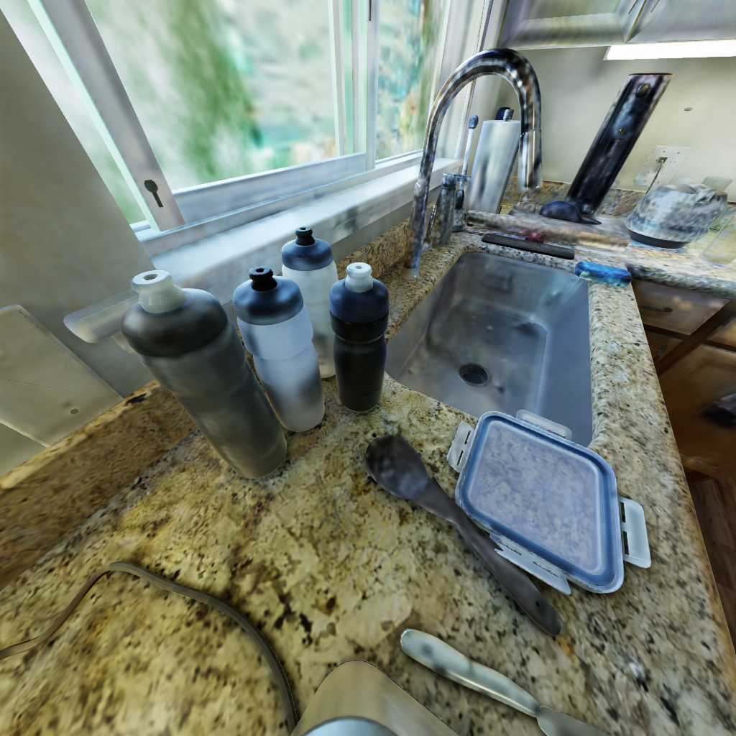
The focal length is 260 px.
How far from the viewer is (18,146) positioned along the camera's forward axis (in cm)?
18.5

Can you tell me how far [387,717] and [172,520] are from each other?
0.309 m

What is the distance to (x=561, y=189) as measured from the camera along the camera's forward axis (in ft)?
4.008

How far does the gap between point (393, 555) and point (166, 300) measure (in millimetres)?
319

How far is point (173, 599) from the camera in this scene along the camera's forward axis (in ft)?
0.835

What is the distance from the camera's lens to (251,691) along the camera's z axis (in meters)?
0.216

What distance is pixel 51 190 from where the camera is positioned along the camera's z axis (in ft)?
0.670

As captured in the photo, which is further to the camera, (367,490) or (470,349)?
(470,349)

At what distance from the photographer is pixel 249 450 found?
275 millimetres

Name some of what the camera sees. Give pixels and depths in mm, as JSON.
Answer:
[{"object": "grey water bottle", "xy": [221, 412], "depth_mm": 227}, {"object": "tall black appliance", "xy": [591, 185], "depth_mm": 1011}, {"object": "clear lid", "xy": [517, 463], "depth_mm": 353}, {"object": "dinner knife", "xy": [459, 667], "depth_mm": 221}, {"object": "dark serving spoon", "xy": [405, 479], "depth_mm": 335}, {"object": "black water bottle", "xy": [360, 346], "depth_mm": 304}]

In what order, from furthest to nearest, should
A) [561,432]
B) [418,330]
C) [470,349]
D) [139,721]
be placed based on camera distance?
[470,349] → [418,330] → [561,432] → [139,721]

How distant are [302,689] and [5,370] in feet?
1.204

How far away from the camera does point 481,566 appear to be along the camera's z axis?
27.7 cm

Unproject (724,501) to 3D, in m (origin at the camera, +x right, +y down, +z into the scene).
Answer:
(1.658, 0.619, 1.188)

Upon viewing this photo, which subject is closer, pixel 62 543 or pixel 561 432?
pixel 62 543

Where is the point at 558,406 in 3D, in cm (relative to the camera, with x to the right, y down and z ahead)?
(46.7, 9.5, 62.9)

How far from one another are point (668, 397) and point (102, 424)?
1693 mm

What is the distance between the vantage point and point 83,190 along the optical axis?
21.9 centimetres
